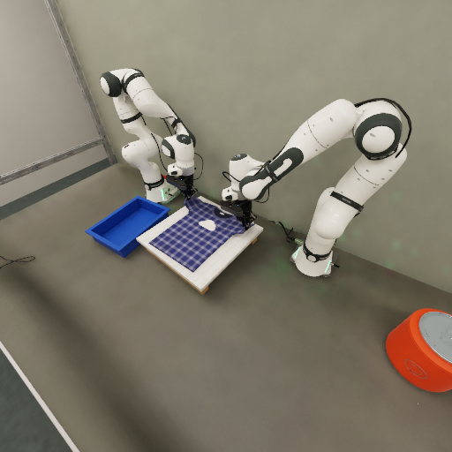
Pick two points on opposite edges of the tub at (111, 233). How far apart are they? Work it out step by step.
Real span ≈ 37.6 cm
Edges: (103, 246), (154, 202)
Apparent span = √((154 − 103)² + (246 − 202)²) = 67 px
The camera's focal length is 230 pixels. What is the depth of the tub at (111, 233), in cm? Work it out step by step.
Distance = focal length × real span / apparent span = 230 × 37.6 / 67 = 129.1 cm
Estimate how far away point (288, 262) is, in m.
1.134
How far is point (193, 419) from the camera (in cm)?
70.3
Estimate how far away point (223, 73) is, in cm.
99.7
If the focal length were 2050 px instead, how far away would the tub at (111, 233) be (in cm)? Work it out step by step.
Distance = focal length × real span / apparent span = 2050 × 37.6 / 67 = 1150.4 cm
